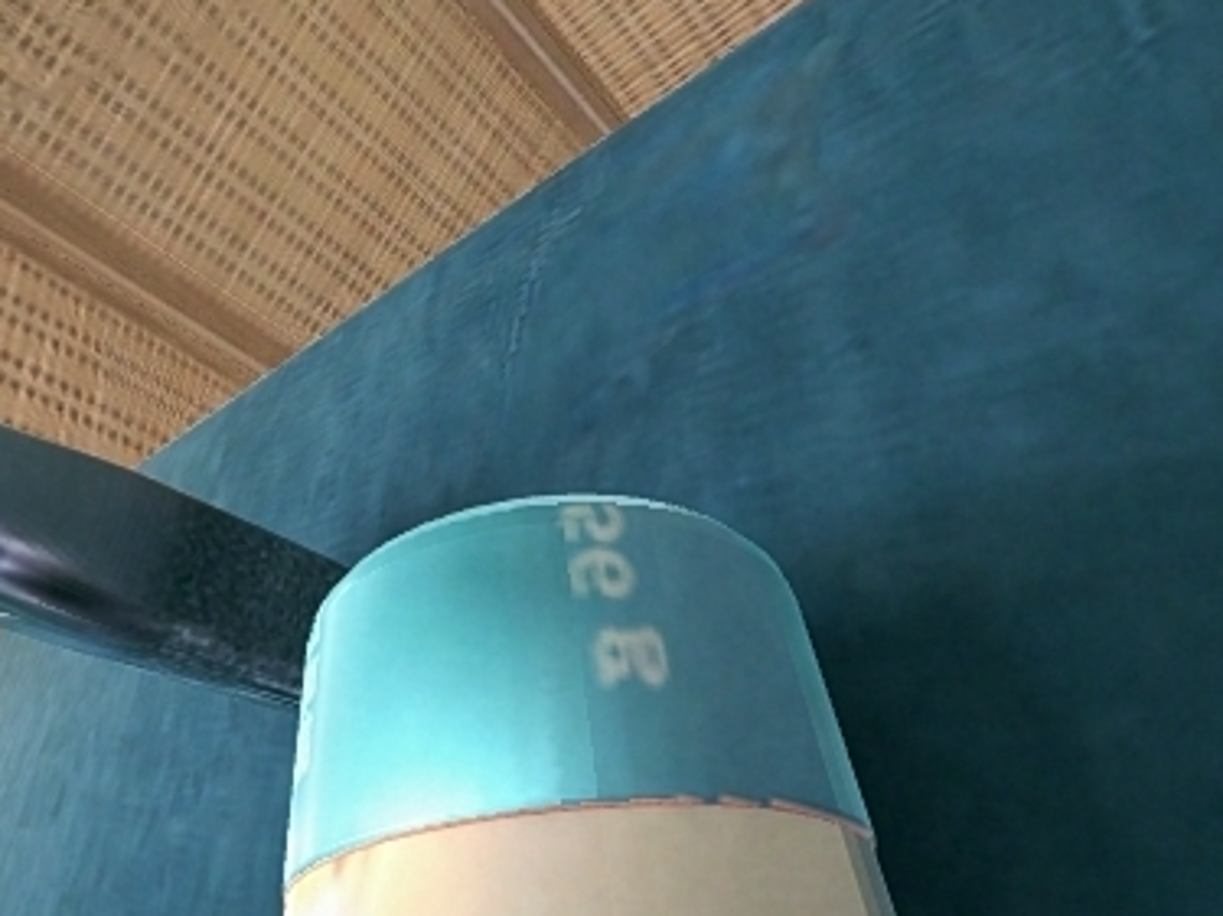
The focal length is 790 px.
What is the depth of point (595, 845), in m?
0.063
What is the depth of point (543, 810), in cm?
6.5
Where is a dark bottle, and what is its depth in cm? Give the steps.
Pixel: (47, 562)
Edge pixels: (58, 644), (122, 466)
Apparent size = √((122 − 58)² + (644 − 466)²) = 189 px
True size ≈ 3.8 cm
Depth = focal length × true size / apparent size = 790 × 3.8 / 189 = 15.9 cm
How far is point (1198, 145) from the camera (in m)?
0.109
